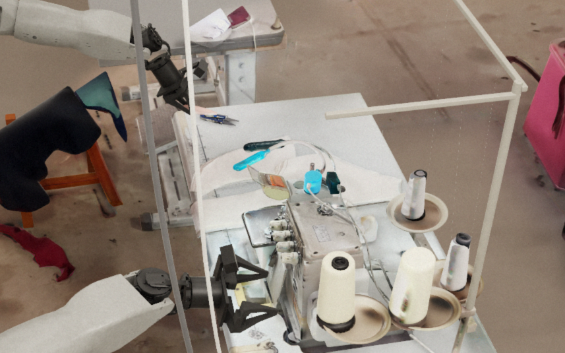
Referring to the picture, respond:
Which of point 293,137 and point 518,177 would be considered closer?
point 293,137

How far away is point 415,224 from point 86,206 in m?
1.733

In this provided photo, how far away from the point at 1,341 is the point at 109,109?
186.0 cm

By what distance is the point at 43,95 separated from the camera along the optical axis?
161.61 inches

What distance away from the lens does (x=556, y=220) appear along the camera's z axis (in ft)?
11.781

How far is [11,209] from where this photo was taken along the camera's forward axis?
319.3cm

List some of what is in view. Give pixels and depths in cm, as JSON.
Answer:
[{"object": "cream thread cone", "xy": [414, 269], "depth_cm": 174.4}, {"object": "white thread cone", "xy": [459, 252], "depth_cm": 190.4}]

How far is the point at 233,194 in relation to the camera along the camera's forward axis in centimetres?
243.6

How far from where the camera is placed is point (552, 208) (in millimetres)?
3642

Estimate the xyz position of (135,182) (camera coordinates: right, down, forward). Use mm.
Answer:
(-543, 22, 3674)

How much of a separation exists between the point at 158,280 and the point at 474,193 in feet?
7.172

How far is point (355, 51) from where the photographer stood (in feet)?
14.613

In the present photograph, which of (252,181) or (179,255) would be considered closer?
(252,181)

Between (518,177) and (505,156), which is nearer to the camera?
(505,156)

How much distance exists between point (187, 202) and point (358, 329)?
1848mm

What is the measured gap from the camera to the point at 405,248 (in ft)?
7.566

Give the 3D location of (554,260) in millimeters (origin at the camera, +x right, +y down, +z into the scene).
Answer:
(918, 284, 3423)

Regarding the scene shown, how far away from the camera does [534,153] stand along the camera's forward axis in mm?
3901
